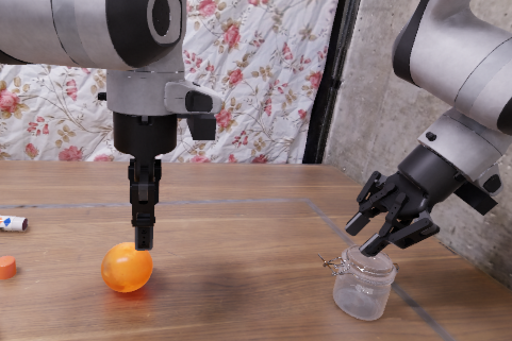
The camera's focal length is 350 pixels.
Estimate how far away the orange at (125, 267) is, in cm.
53.2
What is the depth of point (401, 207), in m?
0.487
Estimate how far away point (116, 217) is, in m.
0.741
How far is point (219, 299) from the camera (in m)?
0.546
